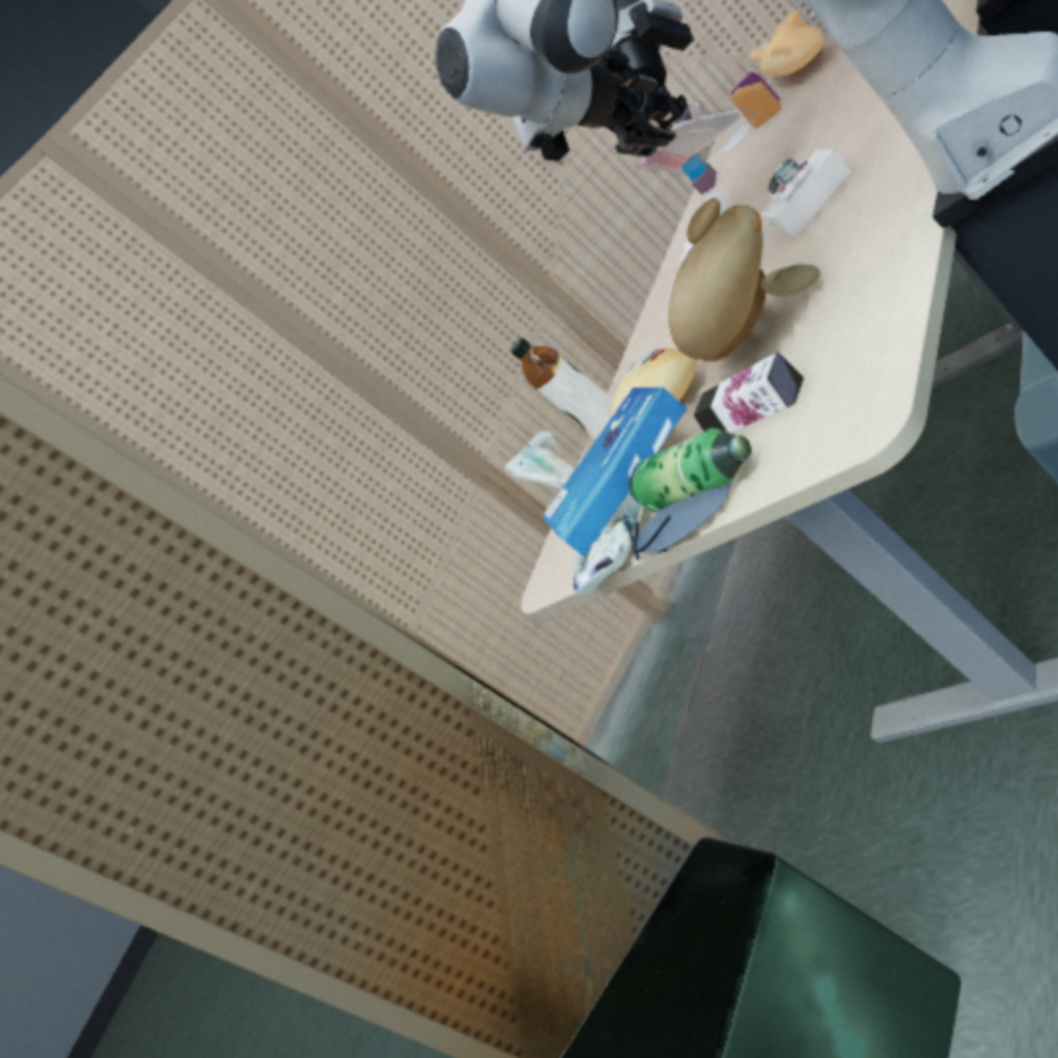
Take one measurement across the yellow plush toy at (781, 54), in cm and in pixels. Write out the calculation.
Real span ≈ 13.5 cm
Endpoints: (764, 73), (811, 25)
Apparent span = √((811 - 764)² + (73 - 25)²) = 67 px
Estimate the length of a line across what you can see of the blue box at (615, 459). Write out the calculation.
Real span ≈ 23.6 cm
Endpoints: (561, 538), (665, 389)
Apparent span = √((665 - 561)² + (538 - 389)²) = 182 px
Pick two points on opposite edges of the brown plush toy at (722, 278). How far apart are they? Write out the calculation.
Real span ≈ 16.2 cm
Endpoints: (670, 331), (763, 238)
Apparent span = √((763 - 670)² + (331 - 238)²) = 132 px
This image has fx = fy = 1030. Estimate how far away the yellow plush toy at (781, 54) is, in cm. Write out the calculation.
Depth = focal length × real span / apparent span = 1030 × 13.5 / 67 = 207.5 cm
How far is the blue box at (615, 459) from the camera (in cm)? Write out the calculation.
Depth = focal length × real span / apparent span = 1030 × 23.6 / 182 = 133.6 cm
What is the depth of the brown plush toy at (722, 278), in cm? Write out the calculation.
Depth = focal length × real span / apparent span = 1030 × 16.2 / 132 = 126.4 cm
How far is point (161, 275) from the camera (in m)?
2.11
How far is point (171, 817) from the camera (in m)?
1.24
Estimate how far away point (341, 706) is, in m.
1.32
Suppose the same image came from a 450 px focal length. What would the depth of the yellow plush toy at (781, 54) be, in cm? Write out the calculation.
Depth = focal length × real span / apparent span = 450 × 13.5 / 67 = 90.7 cm
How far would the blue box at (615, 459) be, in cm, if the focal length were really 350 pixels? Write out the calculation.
Depth = focal length × real span / apparent span = 350 × 23.6 / 182 = 45.4 cm
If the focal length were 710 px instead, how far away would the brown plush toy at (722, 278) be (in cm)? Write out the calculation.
Depth = focal length × real span / apparent span = 710 × 16.2 / 132 = 87.1 cm
